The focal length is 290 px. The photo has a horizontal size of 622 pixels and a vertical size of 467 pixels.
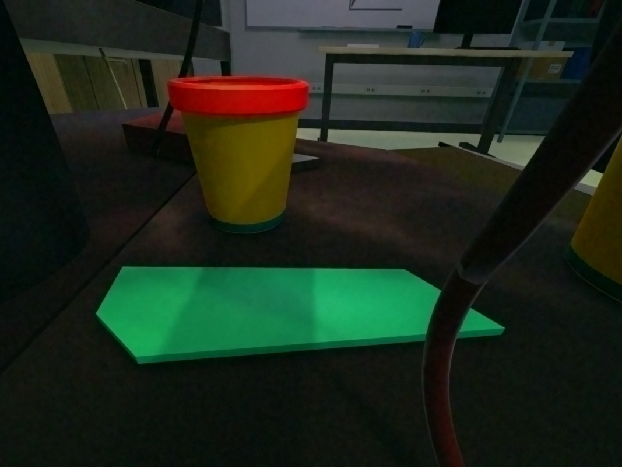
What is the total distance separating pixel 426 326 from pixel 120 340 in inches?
3.27

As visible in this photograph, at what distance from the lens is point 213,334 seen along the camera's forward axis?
0.252 ft

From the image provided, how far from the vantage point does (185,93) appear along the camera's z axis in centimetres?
9.3

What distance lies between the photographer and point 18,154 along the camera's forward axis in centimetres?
8.3

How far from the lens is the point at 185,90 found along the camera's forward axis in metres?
0.092

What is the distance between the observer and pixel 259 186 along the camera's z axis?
0.378 ft

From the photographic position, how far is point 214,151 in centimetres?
10.5

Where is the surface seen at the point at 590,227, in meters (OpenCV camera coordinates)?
(0.099, -0.002, 0.114)

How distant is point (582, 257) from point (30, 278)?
0.194m

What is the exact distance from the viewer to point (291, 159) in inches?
4.93

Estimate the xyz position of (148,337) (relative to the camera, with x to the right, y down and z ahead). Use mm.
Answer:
(-43, 27, 74)

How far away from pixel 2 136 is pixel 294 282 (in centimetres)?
9.8

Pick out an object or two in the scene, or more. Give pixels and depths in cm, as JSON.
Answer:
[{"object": "flat green plate", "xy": [267, 314], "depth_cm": 8.4}, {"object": "yellow tub", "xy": [227, 146], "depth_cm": 10.3}]

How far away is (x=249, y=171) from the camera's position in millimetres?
109

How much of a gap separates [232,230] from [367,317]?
0.227 ft

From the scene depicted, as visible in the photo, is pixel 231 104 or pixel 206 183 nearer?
pixel 231 104
